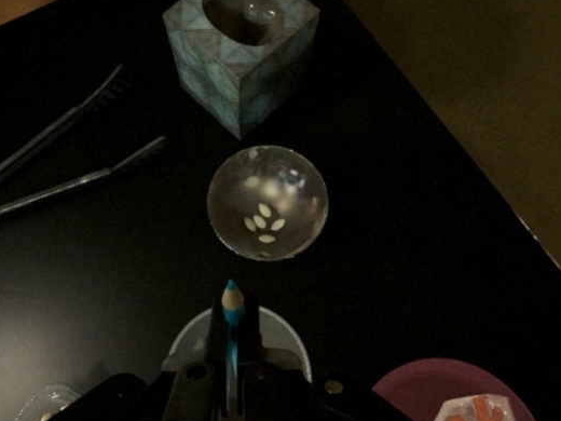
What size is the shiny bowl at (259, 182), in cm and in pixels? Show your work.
Actual span ≈ 12.5 cm
Opposite edges: (207, 204), (327, 204)
Apparent span = 327 - 207 = 120 px
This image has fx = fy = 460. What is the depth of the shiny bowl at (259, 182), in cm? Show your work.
Distance from the camera = focal length · actual span / apparent span = 460 · 12.5 / 120 = 47.9 cm
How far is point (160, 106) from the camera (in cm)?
56.7
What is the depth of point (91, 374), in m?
0.469
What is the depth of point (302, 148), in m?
0.549
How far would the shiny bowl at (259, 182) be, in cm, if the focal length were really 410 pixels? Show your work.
Distance from the camera = focal length · actual span / apparent span = 410 · 12.5 / 120 = 42.7 cm
